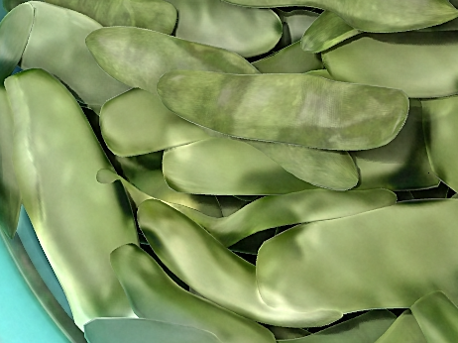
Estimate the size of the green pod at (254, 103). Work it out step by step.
Physical span ≈ 9.8 cm
Opposite edges: (156, 90), (404, 123)
Apparent span = √((404 - 156)² + (123 - 90)²) = 250 px
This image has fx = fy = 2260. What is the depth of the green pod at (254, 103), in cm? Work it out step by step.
Distance = focal length × physical span / apparent span = 2260 × 9.8 / 250 = 88.6 cm
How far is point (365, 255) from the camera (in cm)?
88.5
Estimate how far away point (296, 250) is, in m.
0.885
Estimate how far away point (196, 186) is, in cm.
88.9
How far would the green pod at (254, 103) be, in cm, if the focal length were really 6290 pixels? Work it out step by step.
Distance = focal length × physical span / apparent span = 6290 × 9.8 / 250 = 246.6 cm
